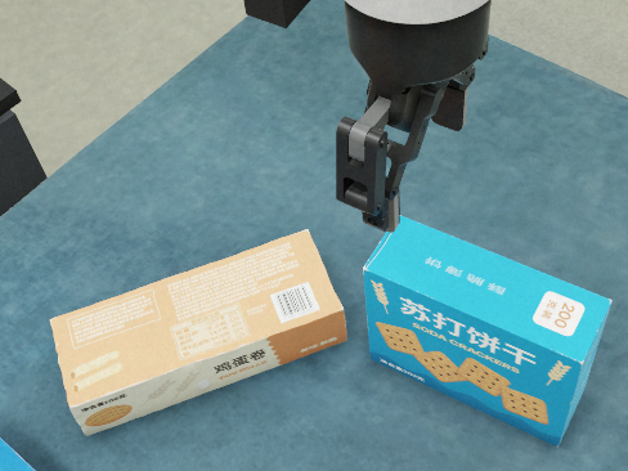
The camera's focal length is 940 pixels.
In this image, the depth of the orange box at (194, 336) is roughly 0.745 m.
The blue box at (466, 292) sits 0.649 m from the camera.
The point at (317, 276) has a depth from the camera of 0.769 m.
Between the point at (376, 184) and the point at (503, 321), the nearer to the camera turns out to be the point at (376, 184).
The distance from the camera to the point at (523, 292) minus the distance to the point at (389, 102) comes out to 0.149 m.
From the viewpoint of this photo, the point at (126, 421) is 0.763 m away.
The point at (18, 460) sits 0.637 m from the camera.
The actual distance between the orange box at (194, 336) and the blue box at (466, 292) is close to 0.226 m.
